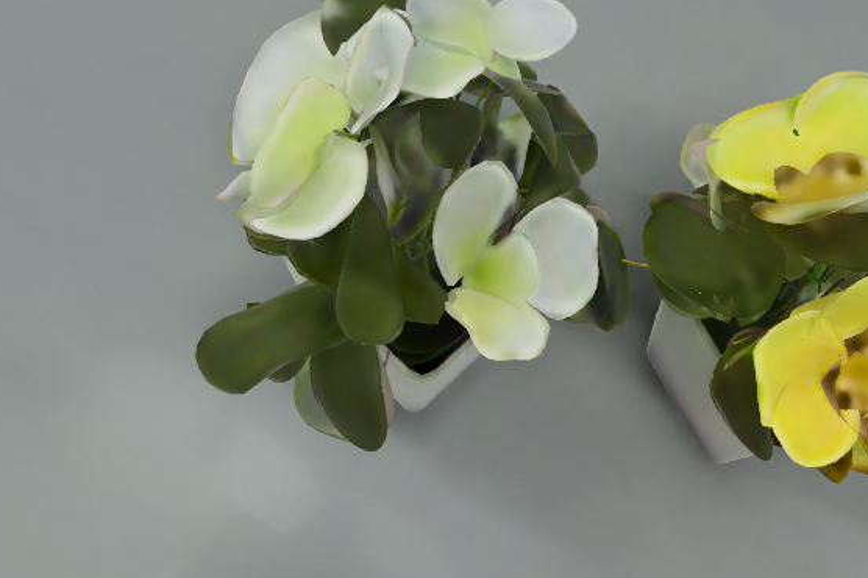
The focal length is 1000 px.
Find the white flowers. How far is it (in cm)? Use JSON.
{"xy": [361, 260], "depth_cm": 24.6}
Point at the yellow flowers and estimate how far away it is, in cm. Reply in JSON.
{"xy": [856, 260], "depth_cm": 24.6}
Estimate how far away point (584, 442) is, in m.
0.371
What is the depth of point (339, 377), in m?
0.275
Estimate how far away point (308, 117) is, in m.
0.244
